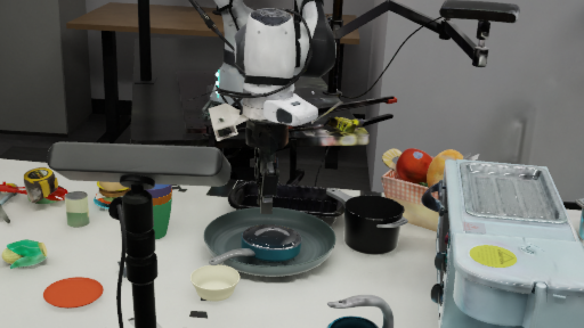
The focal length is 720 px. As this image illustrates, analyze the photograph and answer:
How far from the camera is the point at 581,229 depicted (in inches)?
58.02

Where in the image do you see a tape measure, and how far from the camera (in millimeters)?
[37, 181], 1484 millimeters

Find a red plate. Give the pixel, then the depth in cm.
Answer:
[65, 294], 119.0 cm

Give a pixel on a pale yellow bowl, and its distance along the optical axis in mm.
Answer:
(219, 278), 1240 mm

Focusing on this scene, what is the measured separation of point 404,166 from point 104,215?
2.081 feet

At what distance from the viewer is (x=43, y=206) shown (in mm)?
1518

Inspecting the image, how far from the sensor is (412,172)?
1.504 m

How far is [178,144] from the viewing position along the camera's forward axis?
1.768m

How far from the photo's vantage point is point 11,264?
4.144 feet

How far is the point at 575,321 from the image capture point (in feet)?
2.911

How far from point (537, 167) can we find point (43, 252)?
2.904 ft

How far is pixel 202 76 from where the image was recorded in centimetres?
227.6

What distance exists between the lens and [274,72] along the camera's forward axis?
1.188 m

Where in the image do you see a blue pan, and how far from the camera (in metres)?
[265,254], 1.300 metres

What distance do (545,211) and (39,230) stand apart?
0.943 m

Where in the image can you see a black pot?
(363, 235)

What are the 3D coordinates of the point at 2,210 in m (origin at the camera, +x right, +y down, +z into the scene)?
(-0.595, 0.095, 1.477)

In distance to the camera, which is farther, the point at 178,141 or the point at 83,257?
the point at 178,141

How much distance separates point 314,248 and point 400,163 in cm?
28.7

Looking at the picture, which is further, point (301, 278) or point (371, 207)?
point (371, 207)

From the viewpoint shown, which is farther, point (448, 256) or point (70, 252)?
point (70, 252)

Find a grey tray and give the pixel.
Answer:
(481,186)

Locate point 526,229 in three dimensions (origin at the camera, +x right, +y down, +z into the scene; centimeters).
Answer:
(34.0, 9.5, 104.0)
